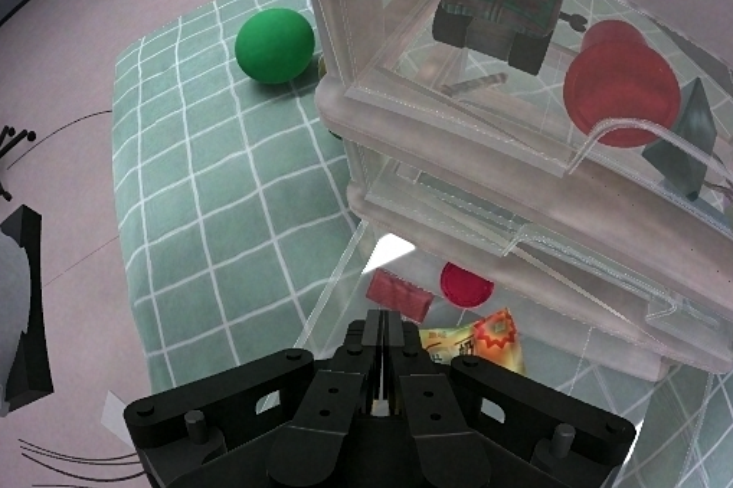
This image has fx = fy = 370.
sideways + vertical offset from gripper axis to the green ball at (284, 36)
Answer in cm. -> left: 7.1 cm, then up: 16.8 cm
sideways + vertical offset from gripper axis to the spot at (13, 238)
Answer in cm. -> left: 33.0 cm, then up: 3.1 cm
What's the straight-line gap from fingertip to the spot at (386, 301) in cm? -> 4.5 cm
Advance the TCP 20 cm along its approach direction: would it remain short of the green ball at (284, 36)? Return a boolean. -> false
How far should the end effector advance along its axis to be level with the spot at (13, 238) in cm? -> 6.1 cm
